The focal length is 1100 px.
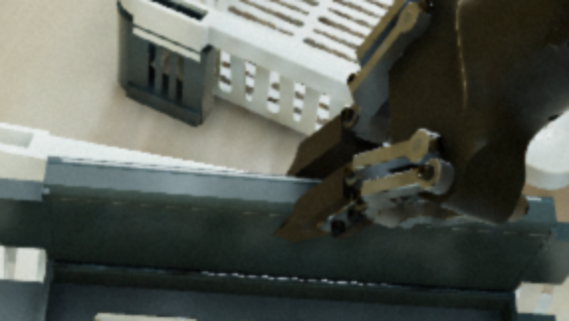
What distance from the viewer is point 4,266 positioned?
548 mm

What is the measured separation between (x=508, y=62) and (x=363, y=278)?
0.165 m

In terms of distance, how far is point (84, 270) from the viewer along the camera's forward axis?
0.448 metres

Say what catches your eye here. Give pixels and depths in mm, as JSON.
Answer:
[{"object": "black slotted holder", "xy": [98, 242], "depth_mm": 436}]

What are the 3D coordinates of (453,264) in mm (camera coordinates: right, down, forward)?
(69, 42, 449)

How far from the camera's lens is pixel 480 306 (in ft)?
1.554

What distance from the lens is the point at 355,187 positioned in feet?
1.257

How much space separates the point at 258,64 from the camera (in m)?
0.643

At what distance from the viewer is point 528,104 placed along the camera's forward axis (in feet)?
1.068

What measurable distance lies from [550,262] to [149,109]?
1.092 feet

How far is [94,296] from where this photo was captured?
0.457 m

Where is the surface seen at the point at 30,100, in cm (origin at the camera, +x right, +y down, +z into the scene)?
(-15.9, -3.8, 70.2)

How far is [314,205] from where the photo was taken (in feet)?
1.312
